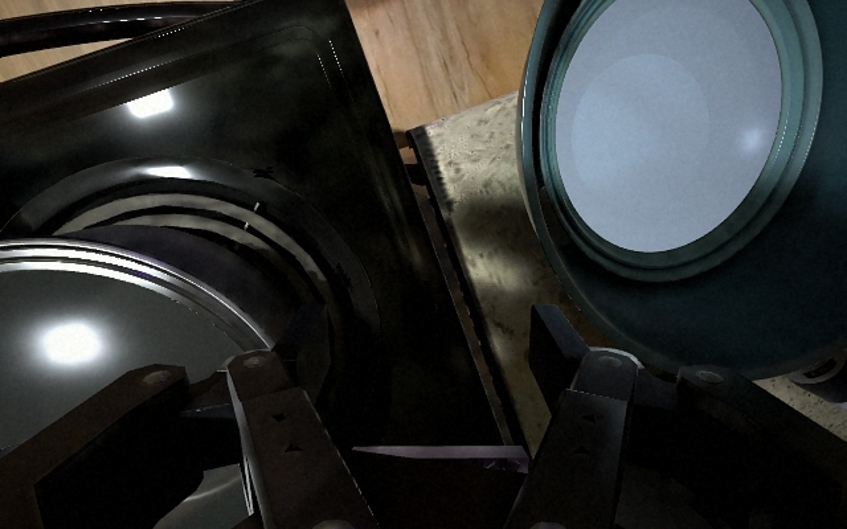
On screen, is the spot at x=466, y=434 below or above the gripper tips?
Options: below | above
below

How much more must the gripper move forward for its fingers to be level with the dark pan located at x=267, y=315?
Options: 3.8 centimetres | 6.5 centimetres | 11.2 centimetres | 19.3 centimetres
6.5 centimetres

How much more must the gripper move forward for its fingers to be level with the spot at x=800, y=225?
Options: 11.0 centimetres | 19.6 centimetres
19.6 centimetres

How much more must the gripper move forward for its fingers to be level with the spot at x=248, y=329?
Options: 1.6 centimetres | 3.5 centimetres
3.5 centimetres

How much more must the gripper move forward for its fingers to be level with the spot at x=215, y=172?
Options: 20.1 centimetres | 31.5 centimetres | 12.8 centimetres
12.8 centimetres

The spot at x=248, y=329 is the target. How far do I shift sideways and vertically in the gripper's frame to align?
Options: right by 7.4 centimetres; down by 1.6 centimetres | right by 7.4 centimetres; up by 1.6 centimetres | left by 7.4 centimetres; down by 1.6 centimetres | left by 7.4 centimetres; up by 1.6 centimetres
left by 7.4 centimetres; down by 1.6 centimetres

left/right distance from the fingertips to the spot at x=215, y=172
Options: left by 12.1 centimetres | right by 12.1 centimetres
left by 12.1 centimetres

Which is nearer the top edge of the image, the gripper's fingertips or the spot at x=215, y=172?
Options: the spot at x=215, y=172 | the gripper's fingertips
the spot at x=215, y=172

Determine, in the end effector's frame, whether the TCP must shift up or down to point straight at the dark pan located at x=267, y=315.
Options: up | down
down

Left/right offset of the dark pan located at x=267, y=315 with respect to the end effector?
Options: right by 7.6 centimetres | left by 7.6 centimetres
left by 7.6 centimetres

